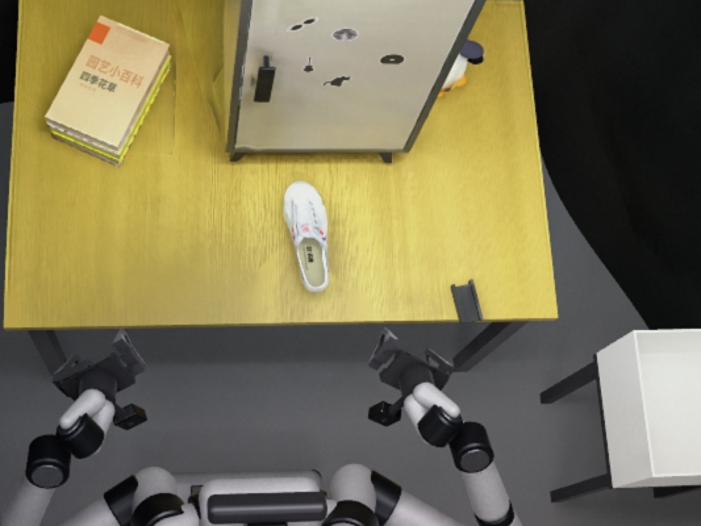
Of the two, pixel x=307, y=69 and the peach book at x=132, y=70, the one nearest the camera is pixel x=307, y=69.
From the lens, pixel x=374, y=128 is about 2.36m away.
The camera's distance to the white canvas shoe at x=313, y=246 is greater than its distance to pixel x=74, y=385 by 0.70m.
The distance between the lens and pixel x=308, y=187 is 2.54m.
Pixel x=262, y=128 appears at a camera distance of 2.33m.
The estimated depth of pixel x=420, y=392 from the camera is 1.84m.
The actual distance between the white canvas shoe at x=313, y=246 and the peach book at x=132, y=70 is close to 0.55m.
